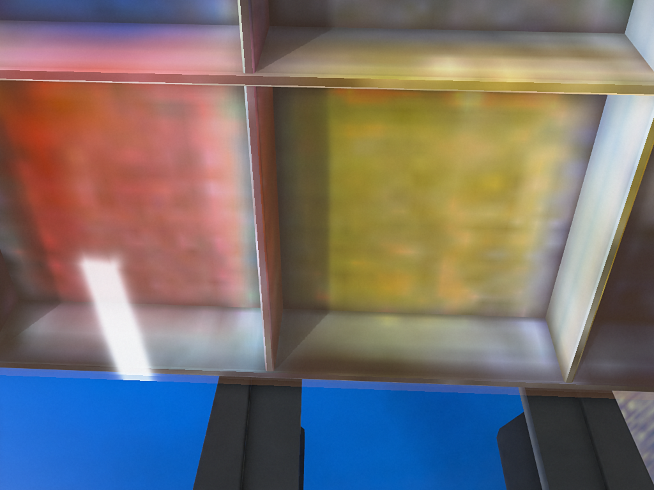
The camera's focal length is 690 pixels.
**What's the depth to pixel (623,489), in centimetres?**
Seen from the camera, pixel (623,489) lies at a depth of 9.1 centimetres.

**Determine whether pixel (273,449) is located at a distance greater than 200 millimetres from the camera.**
No

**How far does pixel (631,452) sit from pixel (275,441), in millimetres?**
The straight-line distance between pixel (275,441) and pixel (631,452) is 49 millimetres.

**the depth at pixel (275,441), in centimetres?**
Looking through the camera, pixel (275,441) is about 9.7 centimetres away.

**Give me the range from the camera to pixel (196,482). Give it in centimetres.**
The z-distance from the camera to pixel (196,482) is 9.2 centimetres.

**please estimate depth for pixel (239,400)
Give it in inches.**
Pixel (239,400) has a depth from the camera of 4.0 inches.

